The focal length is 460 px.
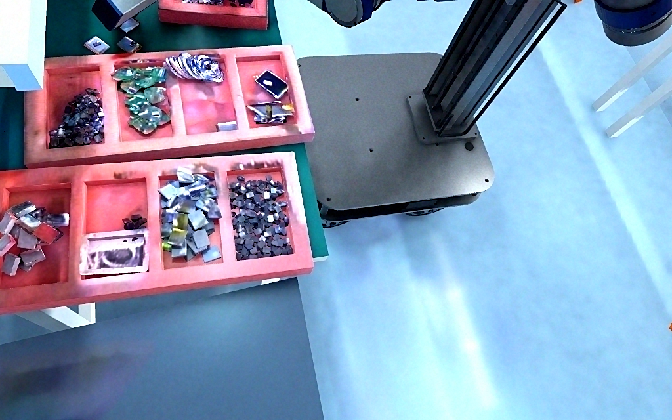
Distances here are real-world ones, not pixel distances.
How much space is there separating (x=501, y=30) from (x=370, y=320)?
0.928 m

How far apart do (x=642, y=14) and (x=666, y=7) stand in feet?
0.083

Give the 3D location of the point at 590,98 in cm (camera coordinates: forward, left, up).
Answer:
(209.4, -116.4, 51.2)

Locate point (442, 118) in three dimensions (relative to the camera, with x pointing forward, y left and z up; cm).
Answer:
(127.6, -29.7, 25.5)

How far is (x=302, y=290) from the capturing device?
4.860 feet

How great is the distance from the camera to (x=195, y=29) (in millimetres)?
951

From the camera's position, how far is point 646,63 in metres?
1.803

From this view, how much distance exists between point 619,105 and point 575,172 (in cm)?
50.4

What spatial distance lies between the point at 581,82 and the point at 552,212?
2.456 ft

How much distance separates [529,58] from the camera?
2128mm

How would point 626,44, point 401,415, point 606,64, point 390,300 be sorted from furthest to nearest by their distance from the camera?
point 606,64
point 390,300
point 401,415
point 626,44

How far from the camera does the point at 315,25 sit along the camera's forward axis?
196.7 centimetres

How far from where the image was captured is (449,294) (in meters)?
1.569

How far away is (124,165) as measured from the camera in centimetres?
76.2

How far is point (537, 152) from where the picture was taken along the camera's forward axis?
1.902 m

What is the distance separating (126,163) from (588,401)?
156.4 centimetres

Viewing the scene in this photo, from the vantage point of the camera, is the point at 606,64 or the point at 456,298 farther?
the point at 606,64

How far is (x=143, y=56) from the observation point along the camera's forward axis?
0.862m

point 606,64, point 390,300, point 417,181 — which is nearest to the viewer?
point 417,181

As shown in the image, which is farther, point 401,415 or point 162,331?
point 401,415

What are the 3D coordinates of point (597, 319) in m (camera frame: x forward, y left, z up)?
(1.633, -0.934, -0.392)

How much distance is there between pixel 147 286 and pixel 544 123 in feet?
5.964

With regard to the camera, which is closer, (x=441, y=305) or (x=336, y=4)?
(x=336, y=4)
